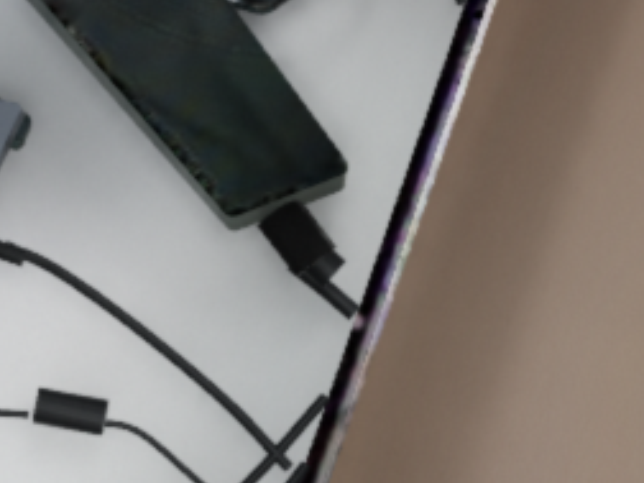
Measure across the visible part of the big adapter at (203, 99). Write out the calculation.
Actual size ≈ 6.8 cm
Edge pixels: (153, 144), (263, 48)
Size in the image = sqrt((263 - 153)^2 + (144 - 48)^2) = 146 px
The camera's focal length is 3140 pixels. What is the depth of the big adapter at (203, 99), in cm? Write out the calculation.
Depth = focal length * actual size / size in the image = 3140 * 6.8 / 146 = 146.2 cm
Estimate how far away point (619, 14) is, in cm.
148.6
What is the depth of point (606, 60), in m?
1.483
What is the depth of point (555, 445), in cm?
146.4
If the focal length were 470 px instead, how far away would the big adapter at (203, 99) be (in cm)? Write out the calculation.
Depth = focal length * actual size / size in the image = 470 * 6.8 / 146 = 21.9 cm
